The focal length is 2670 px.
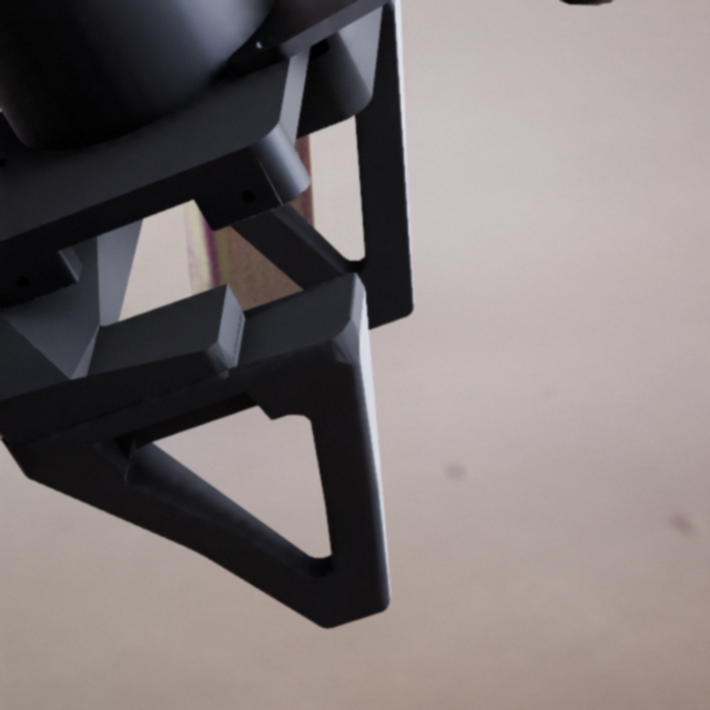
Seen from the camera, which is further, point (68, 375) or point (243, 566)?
point (243, 566)

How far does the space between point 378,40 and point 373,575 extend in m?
0.121

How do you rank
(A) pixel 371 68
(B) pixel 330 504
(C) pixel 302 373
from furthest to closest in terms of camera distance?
(A) pixel 371 68 → (B) pixel 330 504 → (C) pixel 302 373

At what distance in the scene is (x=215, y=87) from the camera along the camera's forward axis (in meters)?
0.481

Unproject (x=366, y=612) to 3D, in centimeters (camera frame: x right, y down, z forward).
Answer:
(0.2, 4.9, 51.0)

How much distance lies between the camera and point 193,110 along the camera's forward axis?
477 millimetres

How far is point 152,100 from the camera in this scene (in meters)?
0.479

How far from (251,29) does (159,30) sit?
2.0 centimetres

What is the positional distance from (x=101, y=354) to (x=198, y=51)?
0.057m

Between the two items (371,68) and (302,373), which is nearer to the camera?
(302,373)

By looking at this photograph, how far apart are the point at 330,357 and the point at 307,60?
0.064m

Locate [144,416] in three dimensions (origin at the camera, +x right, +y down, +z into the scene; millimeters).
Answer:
(-36, 11, 462)

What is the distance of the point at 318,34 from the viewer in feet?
1.563

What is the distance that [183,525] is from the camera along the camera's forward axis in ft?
1.606

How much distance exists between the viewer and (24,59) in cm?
47.7

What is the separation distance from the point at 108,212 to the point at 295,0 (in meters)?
0.056

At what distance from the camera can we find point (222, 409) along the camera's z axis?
1.549 feet

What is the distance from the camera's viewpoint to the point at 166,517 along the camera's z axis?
48.7 cm

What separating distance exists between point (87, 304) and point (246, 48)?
0.054m

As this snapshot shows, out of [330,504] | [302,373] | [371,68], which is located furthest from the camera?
[371,68]

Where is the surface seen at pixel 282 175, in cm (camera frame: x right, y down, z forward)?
(-1.3, -3.1, 46.0)

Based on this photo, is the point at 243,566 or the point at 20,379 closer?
the point at 20,379

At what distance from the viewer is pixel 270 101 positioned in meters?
0.466
